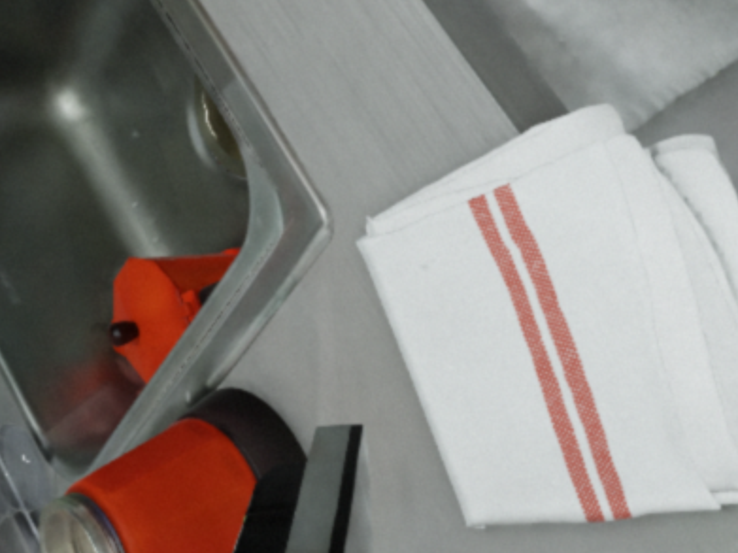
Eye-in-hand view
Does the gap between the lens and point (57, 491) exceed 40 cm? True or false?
true

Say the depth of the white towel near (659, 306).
around 42.8 cm

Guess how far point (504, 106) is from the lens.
around 46.9 cm

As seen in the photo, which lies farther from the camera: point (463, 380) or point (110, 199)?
point (110, 199)

